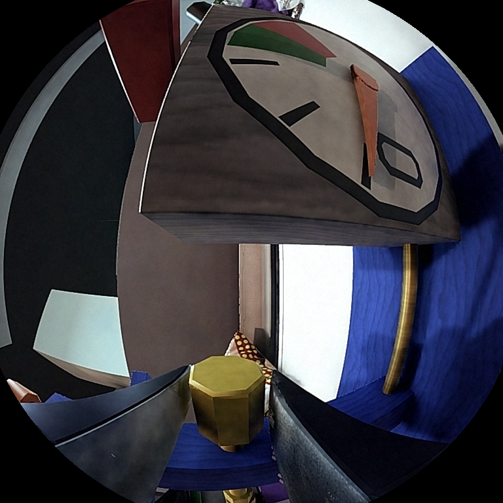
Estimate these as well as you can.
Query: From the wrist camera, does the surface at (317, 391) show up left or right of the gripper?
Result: Right.
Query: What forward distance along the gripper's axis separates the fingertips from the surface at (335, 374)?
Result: Around 94 mm.
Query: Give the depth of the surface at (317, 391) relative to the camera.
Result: Around 169 mm.
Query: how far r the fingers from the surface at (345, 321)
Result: Around 127 mm.
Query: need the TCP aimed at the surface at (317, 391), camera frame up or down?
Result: Down.
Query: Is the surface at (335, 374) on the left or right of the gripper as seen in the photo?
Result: Right.
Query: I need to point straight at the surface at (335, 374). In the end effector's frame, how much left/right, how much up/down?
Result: Right: 89 mm, then down: 65 mm.
